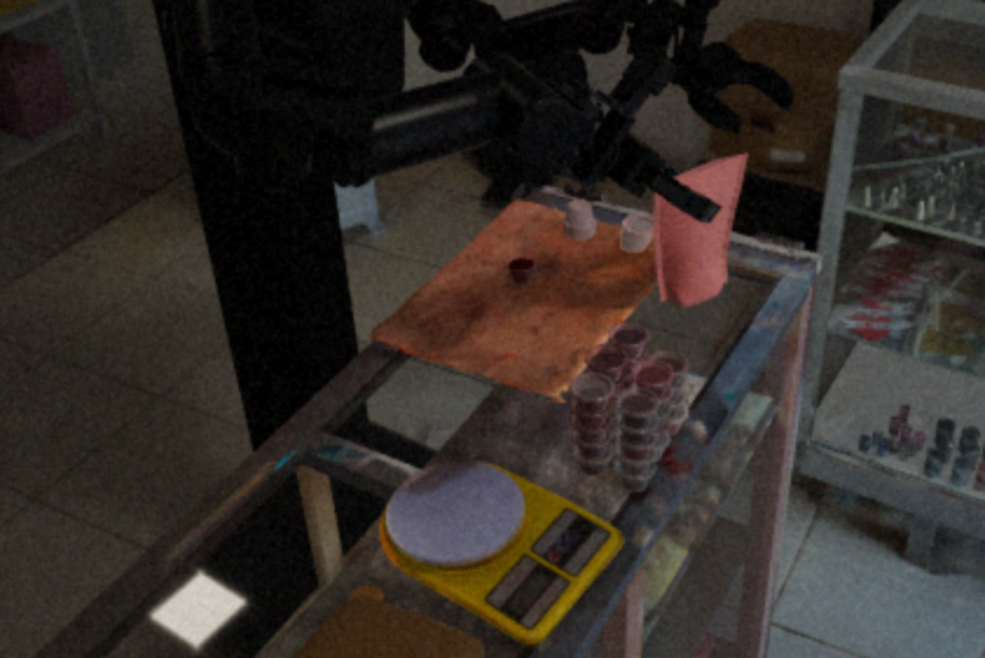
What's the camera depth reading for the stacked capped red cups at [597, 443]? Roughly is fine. 1.3 m, roughly.
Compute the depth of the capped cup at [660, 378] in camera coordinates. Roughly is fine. It's about 1.2 m away.
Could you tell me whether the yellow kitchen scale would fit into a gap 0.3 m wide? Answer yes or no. Yes.
